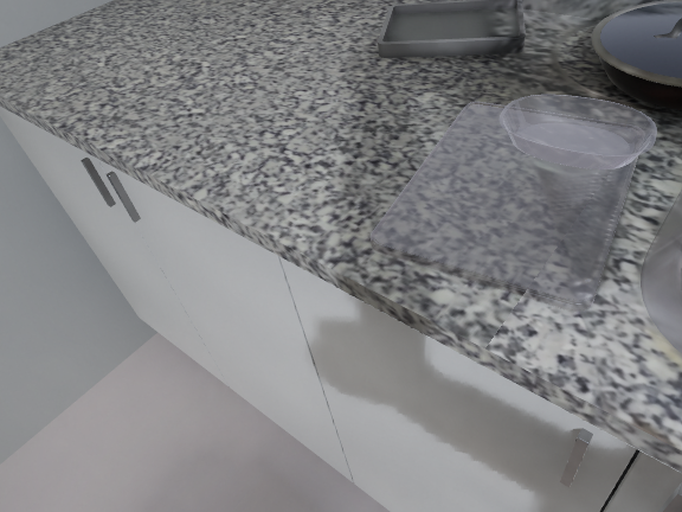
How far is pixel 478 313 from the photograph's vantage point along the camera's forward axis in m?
0.431

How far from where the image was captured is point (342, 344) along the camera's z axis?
0.676m

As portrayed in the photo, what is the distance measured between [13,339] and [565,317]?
1.354 m

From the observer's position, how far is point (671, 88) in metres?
0.557

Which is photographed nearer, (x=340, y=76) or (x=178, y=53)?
(x=340, y=76)

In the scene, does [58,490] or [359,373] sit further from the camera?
[58,490]

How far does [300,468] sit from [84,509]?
539mm

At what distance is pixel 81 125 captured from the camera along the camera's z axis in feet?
2.551

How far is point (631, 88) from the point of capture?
600mm

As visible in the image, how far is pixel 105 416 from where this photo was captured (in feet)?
4.851

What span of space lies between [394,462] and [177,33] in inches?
34.34

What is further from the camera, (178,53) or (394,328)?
(178,53)

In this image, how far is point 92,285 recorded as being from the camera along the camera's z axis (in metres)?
1.428

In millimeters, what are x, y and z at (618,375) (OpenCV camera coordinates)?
(206, 88, 373)

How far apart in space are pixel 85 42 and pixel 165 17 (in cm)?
16.0

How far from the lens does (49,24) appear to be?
3.652 ft

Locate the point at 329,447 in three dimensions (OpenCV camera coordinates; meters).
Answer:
(-0.022, 0.398, 1.072)
